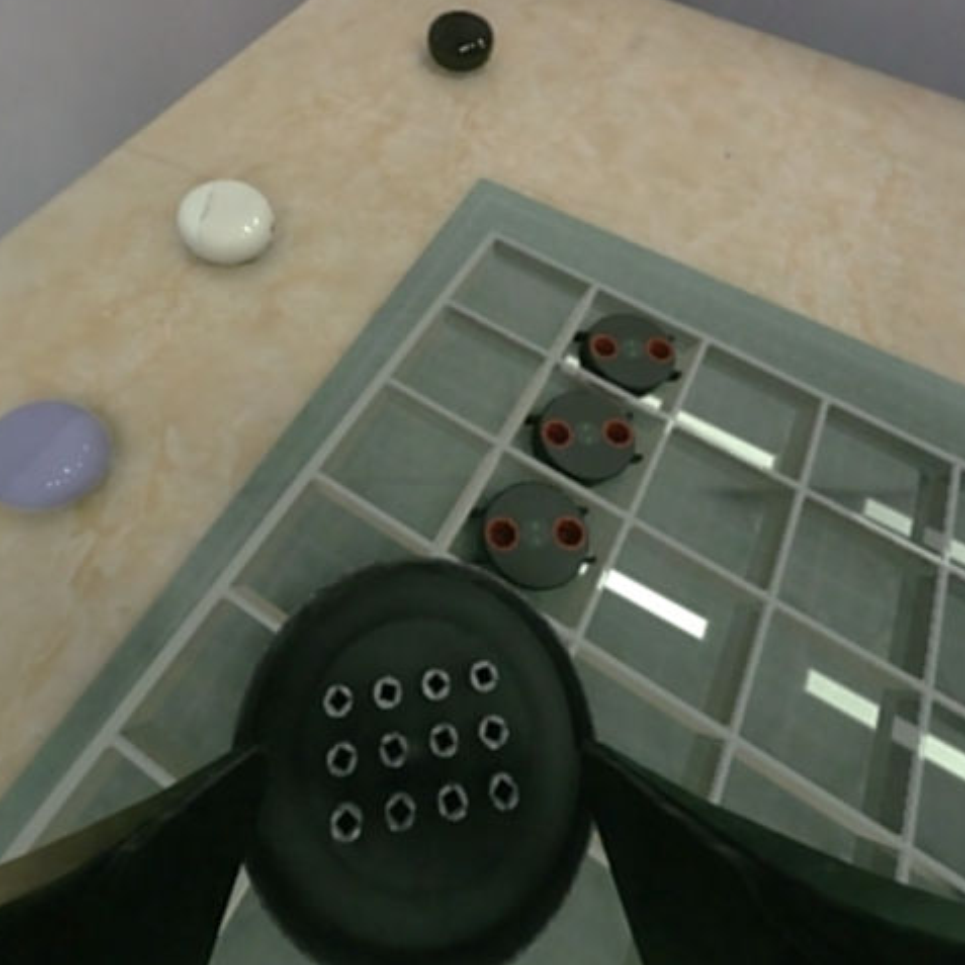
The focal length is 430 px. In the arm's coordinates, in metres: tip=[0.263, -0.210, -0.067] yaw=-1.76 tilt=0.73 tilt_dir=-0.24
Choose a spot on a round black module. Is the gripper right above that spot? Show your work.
Round black module: pixel (516, 551)
Spot straight below the gripper: (420, 713)
Error right in the picture ≈ 0.040 m
Error up in the picture ≈ 0.053 m
Picture right, in the arm's axes = (cos(yaw), sin(yaw)) = (cos(-1.76), sin(-1.76)) = (-0.188, -0.982)
Picture up, in the arm's axes = (-sin(yaw), cos(yaw)) = (0.982, -0.188)
Move = error right × picture right + error up × picture up = 0.040 × (-0.188, -0.982) + 0.053 × (0.982, -0.188) = (0.045, -0.049) m
Target = tip + move = (0.263, -0.210) + (0.045, -0.049) = (0.308, -0.259) m
Distance to move = √(0.045² + (-0.049)²) = 0.067 m
Lined up (within 0.02 m)? 0.067 ≥ 0.02, so no
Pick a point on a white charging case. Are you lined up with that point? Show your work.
White charging case: pixel (237, 221)
Spot straight below the gripper: (420, 713)
Error right in the picture ≈ -0.098 m
Error up in the picture ≈ 0.225 m
Picture right, in the arm's axes = (cos(yaw), sin(yaw)) = (cos(-1.76), sin(-1.76)) = (-0.188, -0.982)
Picture up, in the arm's axes = (-sin(yaw), cos(yaw)) = (0.982, -0.188)
Move = error right × picture right + error up × picture up = -0.098 × (-0.188, -0.982) + 0.225 × (0.982, -0.188) = (0.239, 0.054) m
Target = tip + move = (0.263, -0.210) + (0.239, 0.054) = (0.502, -0.156) m
Distance to move = √(0.239² + 0.054²) = 0.245 m
Lined up (within 0.02 m)? 0.245 ≥ 0.02, so no
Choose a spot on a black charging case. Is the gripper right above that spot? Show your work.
Black charging case: pixel (448, 31)
Spot straight below the gripper: (420, 713)
Error right in the picture ≈ 0.018 m
Error up in the picture ≈ 0.412 m
Picture right, in the arm's axes = (cos(yaw), sin(yaw)) = (cos(-1.76), sin(-1.76)) = (-0.188, -0.982)
Picture up, in the arm's axes = (-sin(yaw), cos(yaw)) = (0.982, -0.188)
Move = error right × picture right + error up × picture up = 0.018 × (-0.188, -0.982) + 0.412 × (0.982, -0.188) = (0.401, -0.095) m
Target = tip + move = (0.263, -0.210) + (0.401, -0.095) = (0.664, -0.305) m
Distance to move = √(0.401² + (-0.095)²) = 0.412 m
Lined up (within 0.02 m)? 0.412 ≥ 0.02, so no
